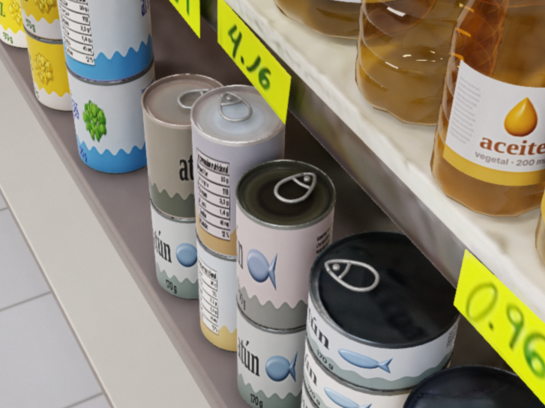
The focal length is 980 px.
depth at the tall fish tin at (292, 233) (metres)	0.567
spatial distance the tuna tin at (325, 385) to the surface at (281, 90) (metres)	0.180
nearer to lens (the tuna tin at (325, 385) / the surface at (70, 226))	tuna tin at (325, 385)
